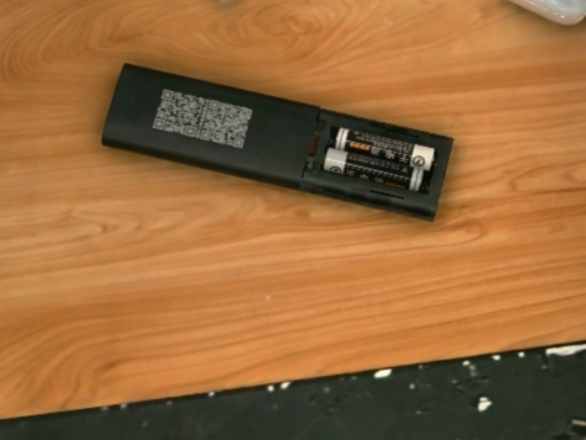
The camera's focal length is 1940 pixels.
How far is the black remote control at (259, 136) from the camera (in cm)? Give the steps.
True span ≈ 15.1 cm
Endpoints: (110, 102), (444, 180)
Span in pixels = √((444 - 110)² + (180 - 102)²) = 343 px
Distance from the camera = focal length × true span / span in pixels = 1940 × 15.1 / 343 = 85.4 cm
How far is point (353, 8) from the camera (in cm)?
88.6
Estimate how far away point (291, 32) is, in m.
0.88
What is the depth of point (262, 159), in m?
0.85
